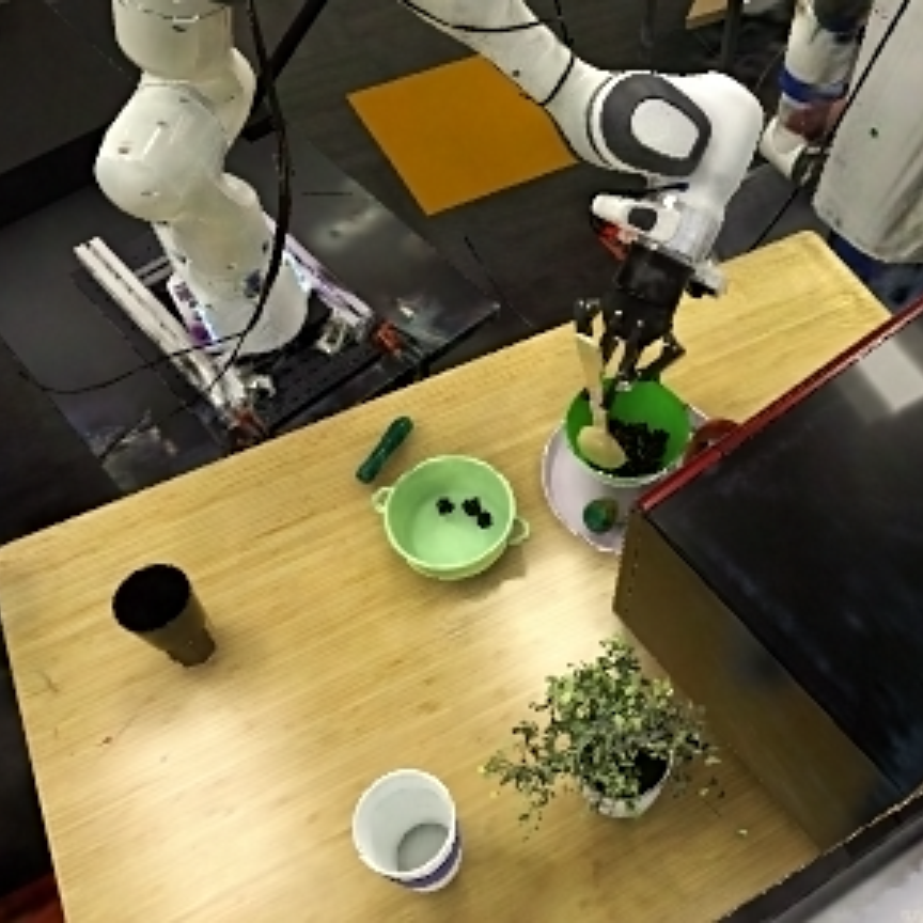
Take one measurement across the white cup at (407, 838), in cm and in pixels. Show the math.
Real span ≈ 10.1 cm
Edges: (407, 769), (407, 887)
Span in pixels = 887 - 769 = 118 px
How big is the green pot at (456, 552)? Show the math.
Real span ≈ 15.6 cm
Edges: (397, 552), (506, 479)
Span in pixels = sqrt((506 - 397)^2 + (552 - 479)^2) = 131 px
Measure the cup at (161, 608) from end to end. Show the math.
Real span ≈ 13.1 cm
Edges: (128, 575), (209, 656)
Span in pixels = sqrt((209 - 128)^2 + (656 - 575)^2) = 115 px
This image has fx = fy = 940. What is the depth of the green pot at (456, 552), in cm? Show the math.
Depth = focal length * real span / span in pixels = 940 * 15.6 / 131 = 111.9 cm
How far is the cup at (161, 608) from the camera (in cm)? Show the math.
Depth = focal length * real span / span in pixels = 940 * 13.1 / 115 = 107.1 cm
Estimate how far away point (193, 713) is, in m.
1.030
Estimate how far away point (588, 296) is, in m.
2.486
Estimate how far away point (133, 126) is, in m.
1.002
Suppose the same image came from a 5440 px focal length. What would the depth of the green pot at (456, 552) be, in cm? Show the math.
Depth = focal length * real span / span in pixels = 5440 * 15.6 / 131 = 647.8 cm
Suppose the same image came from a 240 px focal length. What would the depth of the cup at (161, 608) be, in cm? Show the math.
Depth = focal length * real span / span in pixels = 240 * 13.1 / 115 = 27.3 cm
